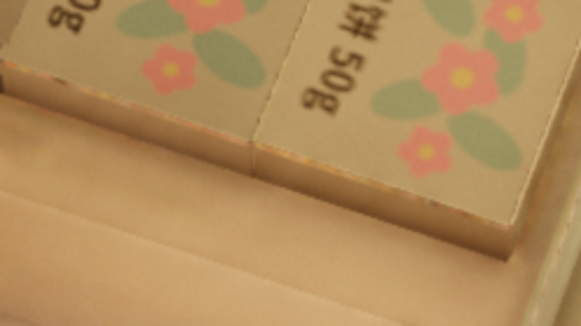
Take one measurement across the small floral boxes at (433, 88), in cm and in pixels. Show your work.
Actual size ≈ 9.0 cm
Edge pixels: (292, 41), (559, 130)
Apparent size = √((559 - 292)² + (130 - 41)²) = 281 px
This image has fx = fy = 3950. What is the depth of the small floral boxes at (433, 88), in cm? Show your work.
Distance from the camera = focal length · actual size / apparent size = 3950 · 9.0 / 281 = 126.5 cm
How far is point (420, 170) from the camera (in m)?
1.24
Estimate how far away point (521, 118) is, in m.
1.25
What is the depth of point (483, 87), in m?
1.26
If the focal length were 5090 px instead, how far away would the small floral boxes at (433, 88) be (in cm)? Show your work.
Distance from the camera = focal length · actual size / apparent size = 5090 · 9.0 / 281 = 163.0 cm
